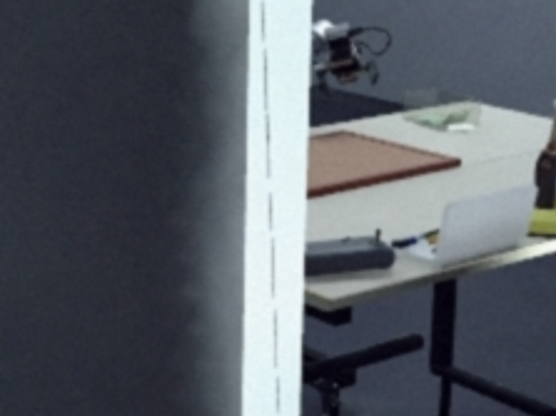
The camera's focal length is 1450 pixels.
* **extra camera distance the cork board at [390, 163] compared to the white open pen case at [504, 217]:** 0.50m
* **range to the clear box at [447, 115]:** 3.01m
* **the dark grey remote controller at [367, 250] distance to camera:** 2.09m
